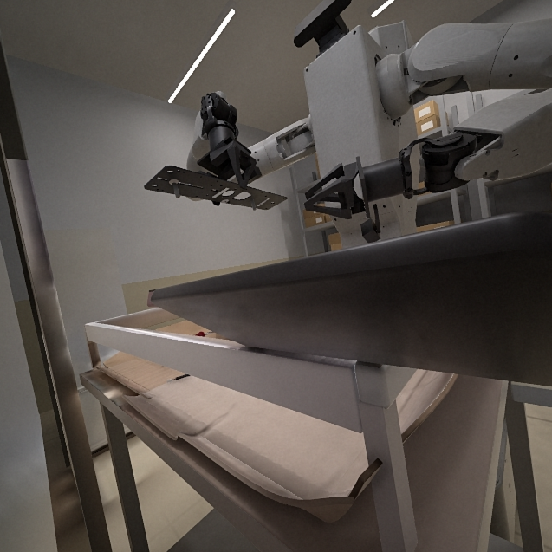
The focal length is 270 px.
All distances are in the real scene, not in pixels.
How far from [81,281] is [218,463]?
5.001ft

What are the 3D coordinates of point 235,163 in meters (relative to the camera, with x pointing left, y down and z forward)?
(0.079, -0.219, 0.519)

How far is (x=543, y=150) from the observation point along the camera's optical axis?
369 millimetres

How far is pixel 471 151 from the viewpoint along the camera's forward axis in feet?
1.189

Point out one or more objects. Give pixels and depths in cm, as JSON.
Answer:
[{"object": "black metal back plate", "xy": [162, 186], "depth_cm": 44.4}]

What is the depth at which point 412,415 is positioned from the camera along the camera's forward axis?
197mm

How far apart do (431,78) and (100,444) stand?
1.995 meters

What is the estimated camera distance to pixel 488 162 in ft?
1.183

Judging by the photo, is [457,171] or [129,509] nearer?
[457,171]

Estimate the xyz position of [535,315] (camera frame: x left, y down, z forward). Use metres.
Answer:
(-0.047, 0.007, 0.049)

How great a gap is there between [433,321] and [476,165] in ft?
1.340

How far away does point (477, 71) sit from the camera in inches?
23.10

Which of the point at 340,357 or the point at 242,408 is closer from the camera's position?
the point at 340,357

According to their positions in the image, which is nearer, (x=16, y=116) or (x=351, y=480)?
(x=351, y=480)

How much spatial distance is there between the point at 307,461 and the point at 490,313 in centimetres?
19.3

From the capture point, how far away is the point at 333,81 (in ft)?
2.376

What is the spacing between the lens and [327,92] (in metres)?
0.739

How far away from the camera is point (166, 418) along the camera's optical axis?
29.0 cm
